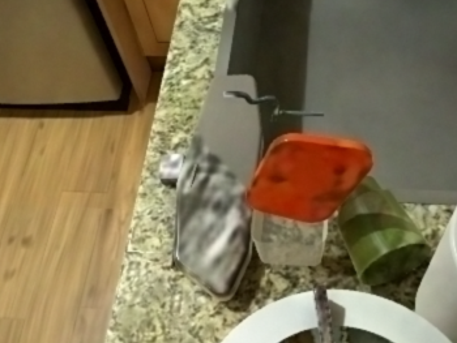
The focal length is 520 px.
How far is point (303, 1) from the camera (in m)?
0.997
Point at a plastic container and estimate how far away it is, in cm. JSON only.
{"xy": [291, 213], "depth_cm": 53.6}
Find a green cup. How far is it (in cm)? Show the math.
Location: (374, 238)
Endpoints: (348, 253), (405, 211)
Apparent size = sqrt((405 - 348)**2 + (253 - 211)**2) = 71 px
Real size ~ 7.2 cm
Distance = focal length * real size / apparent size = 520 * 7.2 / 71 = 52.7 cm
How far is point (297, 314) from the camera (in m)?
0.256
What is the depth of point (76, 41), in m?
1.483
